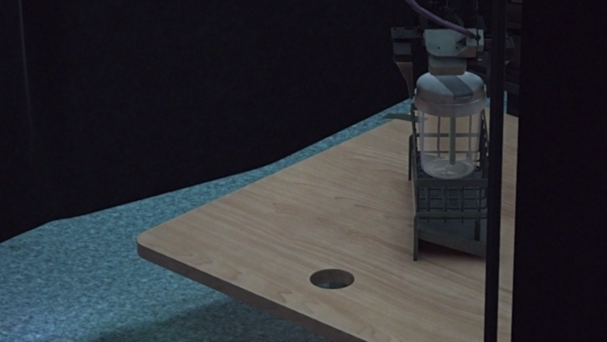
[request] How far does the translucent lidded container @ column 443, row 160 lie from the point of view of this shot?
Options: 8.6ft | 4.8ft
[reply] 8.6ft
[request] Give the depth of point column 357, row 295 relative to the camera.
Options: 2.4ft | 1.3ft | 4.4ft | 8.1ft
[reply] 8.1ft
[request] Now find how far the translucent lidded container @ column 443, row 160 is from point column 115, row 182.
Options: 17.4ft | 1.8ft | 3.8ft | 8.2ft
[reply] 3.8ft
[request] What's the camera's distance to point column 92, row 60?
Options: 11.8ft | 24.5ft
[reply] 11.8ft
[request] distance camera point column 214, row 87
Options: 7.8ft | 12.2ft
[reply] 12.2ft
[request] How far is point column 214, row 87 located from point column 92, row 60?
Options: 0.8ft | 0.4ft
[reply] 0.8ft
